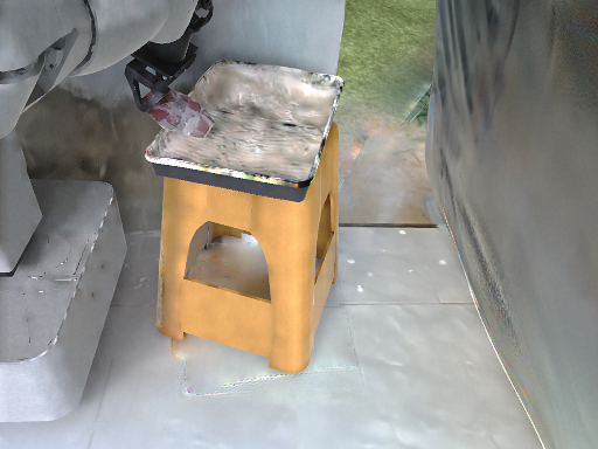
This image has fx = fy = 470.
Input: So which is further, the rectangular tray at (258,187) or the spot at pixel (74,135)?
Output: The spot at pixel (74,135).
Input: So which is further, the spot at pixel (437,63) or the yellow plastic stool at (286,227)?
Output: The spot at pixel (437,63).
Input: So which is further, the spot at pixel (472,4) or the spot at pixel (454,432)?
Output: The spot at pixel (454,432).
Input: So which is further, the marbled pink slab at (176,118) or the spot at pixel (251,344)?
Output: The spot at pixel (251,344).
